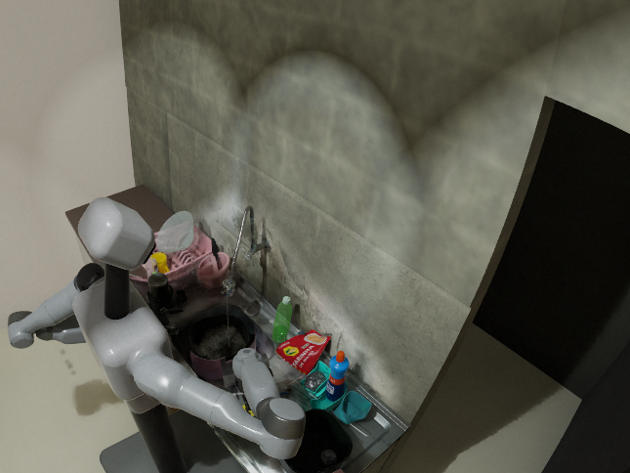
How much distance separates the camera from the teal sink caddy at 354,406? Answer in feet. 4.9 ft
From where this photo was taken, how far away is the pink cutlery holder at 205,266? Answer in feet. 6.2 ft
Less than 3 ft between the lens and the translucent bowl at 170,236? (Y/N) N
